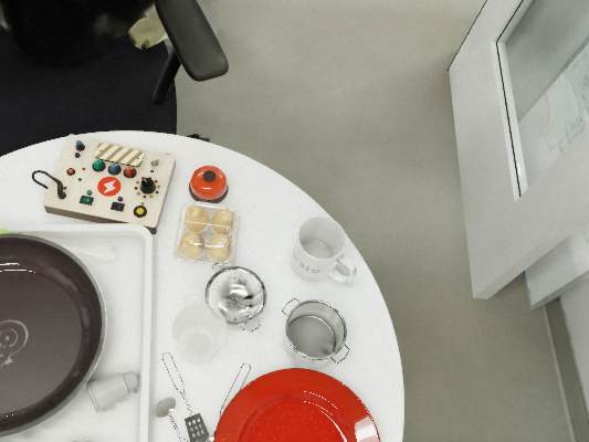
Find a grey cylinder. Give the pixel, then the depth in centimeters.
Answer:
(117, 383), 94.2 centimeters

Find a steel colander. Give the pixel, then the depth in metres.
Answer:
(254, 300), 1.064 metres

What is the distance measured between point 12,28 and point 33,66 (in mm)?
98

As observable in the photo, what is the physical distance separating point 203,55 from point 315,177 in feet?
2.606

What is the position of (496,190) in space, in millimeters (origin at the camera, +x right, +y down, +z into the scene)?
(585, -88, 1859)

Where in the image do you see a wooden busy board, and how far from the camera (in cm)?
[88, 176], 110.6 cm

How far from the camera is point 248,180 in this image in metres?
1.183

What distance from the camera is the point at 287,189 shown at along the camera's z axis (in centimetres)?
118.8

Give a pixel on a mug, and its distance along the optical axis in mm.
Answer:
(316, 241), 1139 mm

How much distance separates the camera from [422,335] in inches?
74.13

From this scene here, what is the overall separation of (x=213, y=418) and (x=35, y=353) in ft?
0.957

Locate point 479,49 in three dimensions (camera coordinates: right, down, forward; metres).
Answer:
(0.599, -0.558, 2.086)

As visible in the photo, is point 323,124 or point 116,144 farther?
point 323,124

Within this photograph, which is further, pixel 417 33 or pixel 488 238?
pixel 417 33

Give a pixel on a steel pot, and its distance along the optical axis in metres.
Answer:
[316,333], 1.069 metres

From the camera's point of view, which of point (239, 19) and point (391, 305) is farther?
point (239, 19)

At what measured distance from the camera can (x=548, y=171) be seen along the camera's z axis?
1.579 meters

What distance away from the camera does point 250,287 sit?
107.2 cm

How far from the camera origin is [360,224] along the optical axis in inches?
79.47

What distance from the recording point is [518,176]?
178.3 centimetres

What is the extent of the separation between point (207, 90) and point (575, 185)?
1223mm

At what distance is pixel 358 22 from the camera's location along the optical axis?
2.409 m

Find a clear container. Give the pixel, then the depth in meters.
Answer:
(199, 335), 1.037 meters
